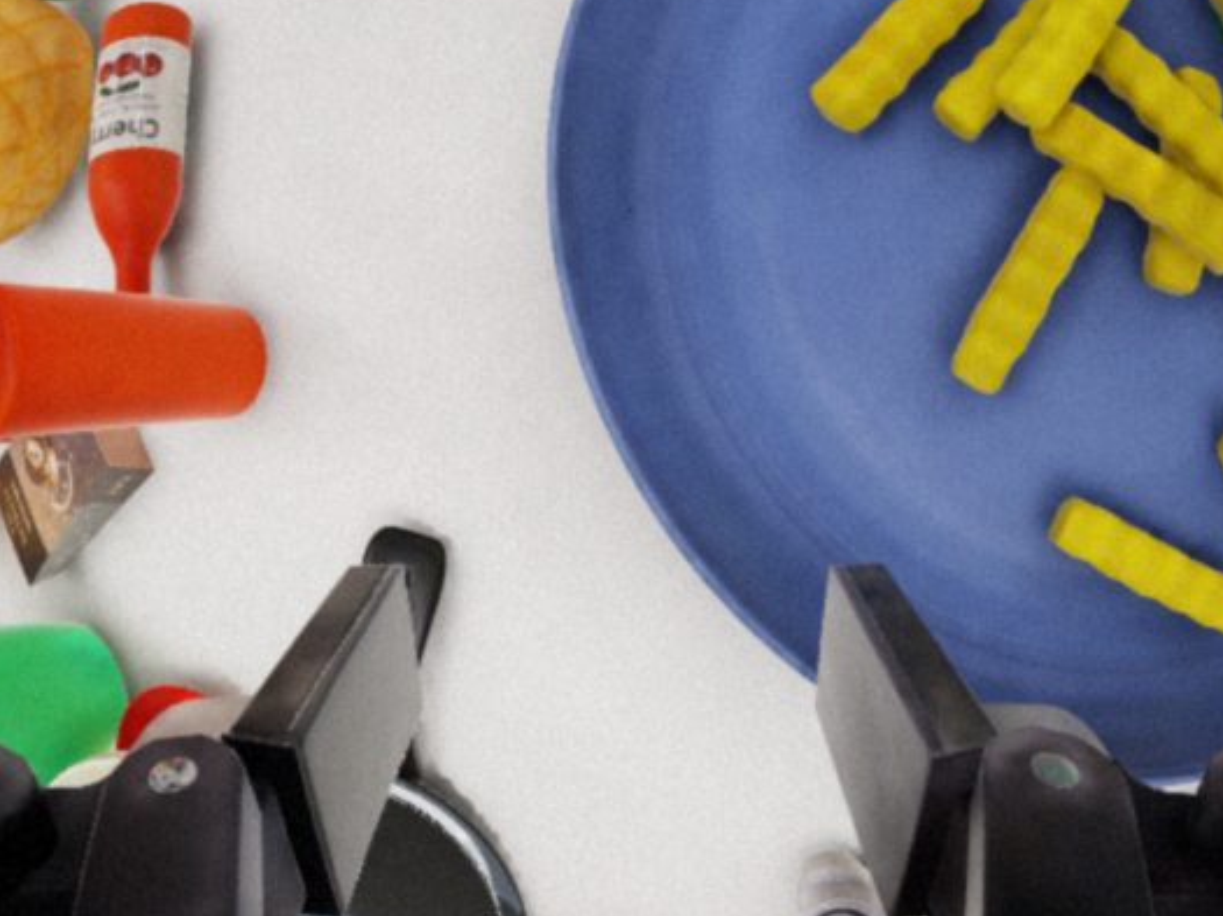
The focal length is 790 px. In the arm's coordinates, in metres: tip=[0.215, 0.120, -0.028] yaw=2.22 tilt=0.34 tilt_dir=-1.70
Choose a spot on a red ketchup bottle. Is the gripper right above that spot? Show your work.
Red ketchup bottle: at (36, 348)
Going straight down, the gripper lands at: (700, 531)
Offset right in the image: about -0.130 m
Offset up in the image: about 0.040 m
Image right, in the arm's axes = (cos(yaw), sin(yaw)) = (cos(2.22), sin(2.22)) = (-0.605, 0.797)
Image up, in the arm's axes = (-sin(yaw), cos(yaw)) = (-0.797, -0.605)
Move = offset right * image right + offset up * image up = -0.130 * (-0.605, 0.797) + 0.040 * (-0.797, -0.605) = (0.047, -0.128) m
Target = tip + move = (0.215, 0.120) + (0.047, -0.128) = (0.262, -0.008) m
Length of the move = sqrt(0.047^2 + (-0.128)^2) = 0.136 m
Lined up (within 0.02 m)? 0.136 >= 0.02, so no
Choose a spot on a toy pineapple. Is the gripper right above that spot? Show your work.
Toy pineapple: at (1, 154)
Going straight down, the gripper lands at: (700, 531)
Offset right in the image: about -0.228 m
Offset up in the image: about 0.114 m
Image right, in the arm's axes = (cos(yaw), sin(yaw)) = (cos(2.22), sin(2.22)) = (-0.605, 0.797)
Image up, in the arm's axes = (-sin(yaw), cos(yaw)) = (-0.797, -0.605)
Move = offset right * image right + offset up * image up = -0.228 * (-0.605, 0.797) + 0.114 * (-0.797, -0.605) = (0.047, -0.251) m
Target = tip + move = (0.215, 0.120) + (0.047, -0.251) = (0.262, -0.131) m
Length of the move = sqrt(0.047^2 + (-0.251)^2) = 0.255 m
Lined up (within 0.02 m)? 0.255 >= 0.02, so no
